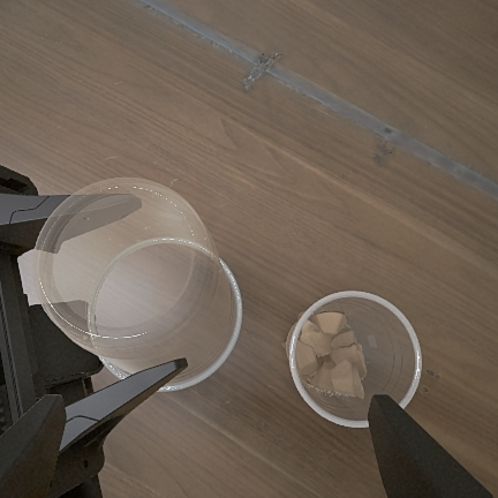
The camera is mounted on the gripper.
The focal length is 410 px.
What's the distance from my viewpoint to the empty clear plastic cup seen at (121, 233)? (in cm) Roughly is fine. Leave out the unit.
14

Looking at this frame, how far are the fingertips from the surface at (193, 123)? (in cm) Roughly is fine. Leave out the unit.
39

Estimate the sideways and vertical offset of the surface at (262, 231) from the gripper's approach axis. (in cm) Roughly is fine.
4 right, 10 down

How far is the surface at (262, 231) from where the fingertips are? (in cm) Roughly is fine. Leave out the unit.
33

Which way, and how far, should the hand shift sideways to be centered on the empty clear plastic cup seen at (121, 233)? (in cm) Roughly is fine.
3 left

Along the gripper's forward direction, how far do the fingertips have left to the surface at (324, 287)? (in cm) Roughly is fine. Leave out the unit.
28

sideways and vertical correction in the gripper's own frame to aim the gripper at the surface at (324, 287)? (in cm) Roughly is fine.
11 right, 14 down

